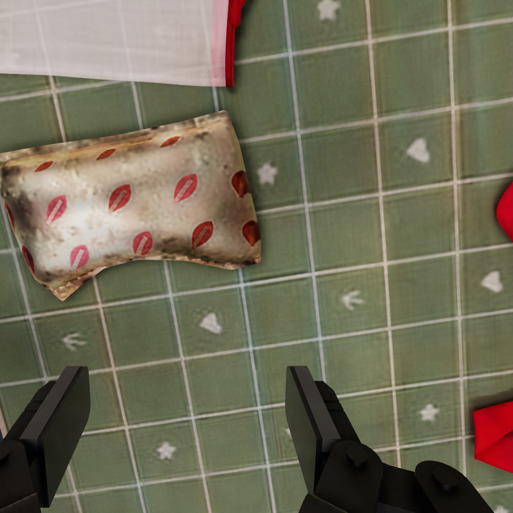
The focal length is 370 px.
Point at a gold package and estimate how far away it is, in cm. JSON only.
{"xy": [199, 187], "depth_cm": 22.4}
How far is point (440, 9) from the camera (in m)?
0.229
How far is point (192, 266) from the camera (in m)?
0.256
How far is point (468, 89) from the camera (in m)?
0.238
